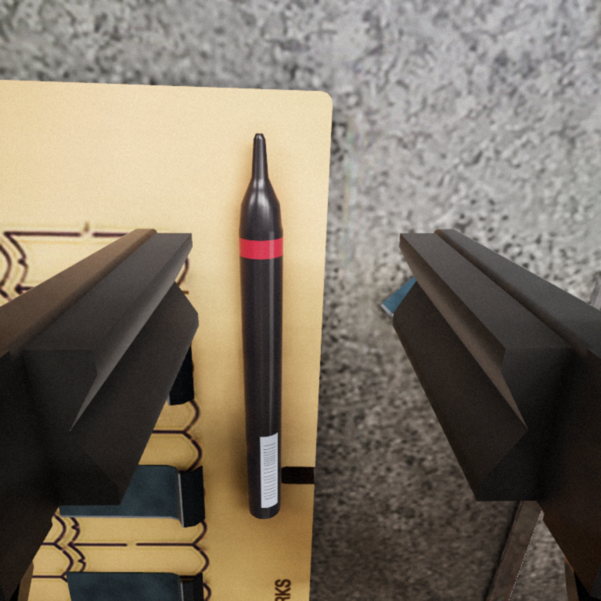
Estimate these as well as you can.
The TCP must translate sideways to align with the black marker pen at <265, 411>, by one centimetre to the left.
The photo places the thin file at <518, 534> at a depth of twenty centimetres.
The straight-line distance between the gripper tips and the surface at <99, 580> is sixteen centimetres.
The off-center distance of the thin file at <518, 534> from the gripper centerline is nine centimetres to the right.
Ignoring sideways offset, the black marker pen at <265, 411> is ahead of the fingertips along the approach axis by two centimetres.
